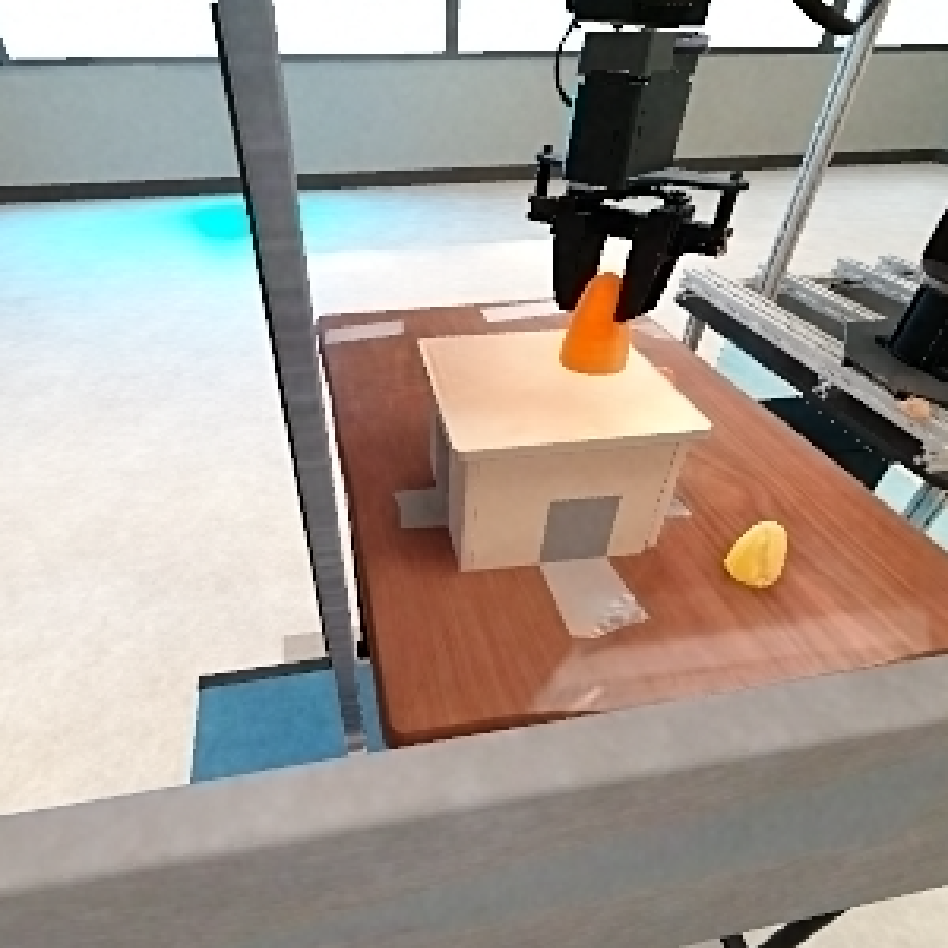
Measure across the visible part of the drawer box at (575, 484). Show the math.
Physical size ≈ 19.3 cm
Edges: (430, 450), (691, 512)
Apparent size = √((691 − 430)² + (512 − 450)²) = 268 px
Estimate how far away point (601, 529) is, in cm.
36.9
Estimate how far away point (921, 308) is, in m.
0.52
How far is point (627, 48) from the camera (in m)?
0.21
